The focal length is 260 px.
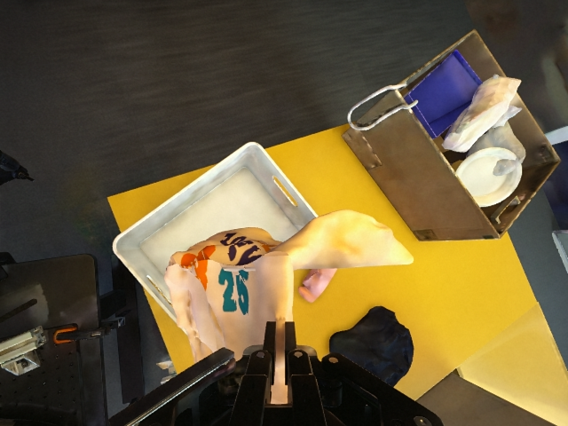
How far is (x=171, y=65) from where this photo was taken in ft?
4.910

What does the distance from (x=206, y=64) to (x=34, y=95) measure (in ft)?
2.815

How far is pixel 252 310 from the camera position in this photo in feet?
0.825

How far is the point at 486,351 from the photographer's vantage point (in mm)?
945

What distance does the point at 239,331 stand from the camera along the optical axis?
10.52 inches

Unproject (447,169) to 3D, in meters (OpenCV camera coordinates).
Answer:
(0.409, -0.110, 0.661)

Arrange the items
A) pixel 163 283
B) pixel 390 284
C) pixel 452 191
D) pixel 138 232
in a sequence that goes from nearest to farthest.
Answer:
1. pixel 138 232
2. pixel 163 283
3. pixel 452 191
4. pixel 390 284

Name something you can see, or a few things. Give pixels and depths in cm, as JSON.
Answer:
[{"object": "white plastic bag", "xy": [481, 114], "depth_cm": 64.0}, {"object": "pink cloth", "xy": [312, 279], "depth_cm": 75.8}, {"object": "blue open container", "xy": [452, 90], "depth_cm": 78.3}, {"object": "white plate", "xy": [480, 169], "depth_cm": 72.9}]

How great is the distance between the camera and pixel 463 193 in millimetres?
671

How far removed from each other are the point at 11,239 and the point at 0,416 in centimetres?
94.9

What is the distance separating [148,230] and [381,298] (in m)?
0.712

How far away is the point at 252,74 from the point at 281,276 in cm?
169.9

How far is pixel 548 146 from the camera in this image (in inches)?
30.81

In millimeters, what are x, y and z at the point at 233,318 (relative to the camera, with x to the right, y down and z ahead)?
(-52, 109, 276)

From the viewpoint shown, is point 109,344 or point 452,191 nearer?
point 452,191

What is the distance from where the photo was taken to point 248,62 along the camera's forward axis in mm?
1634

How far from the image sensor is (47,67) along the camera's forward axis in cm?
131.7

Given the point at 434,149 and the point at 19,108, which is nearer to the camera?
the point at 434,149
